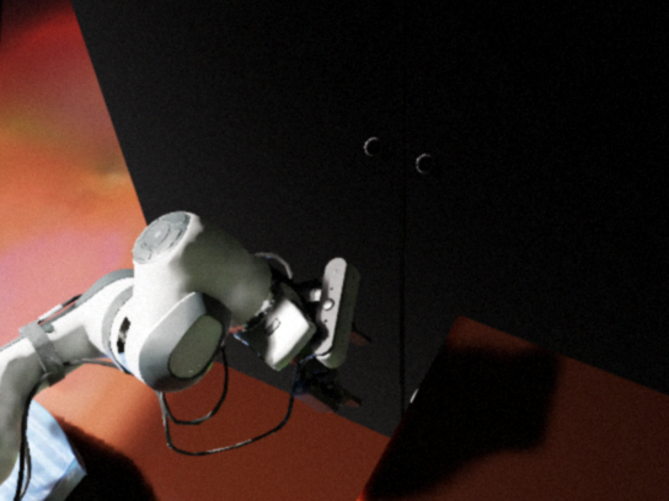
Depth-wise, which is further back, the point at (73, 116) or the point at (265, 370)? Looks like the point at (73, 116).
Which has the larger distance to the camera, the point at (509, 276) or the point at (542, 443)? Looks like the point at (509, 276).
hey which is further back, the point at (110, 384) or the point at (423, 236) It would be the point at (110, 384).
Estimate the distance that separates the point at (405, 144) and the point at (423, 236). It's about 0.17 meters.
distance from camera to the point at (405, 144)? It's about 1.32 meters away.
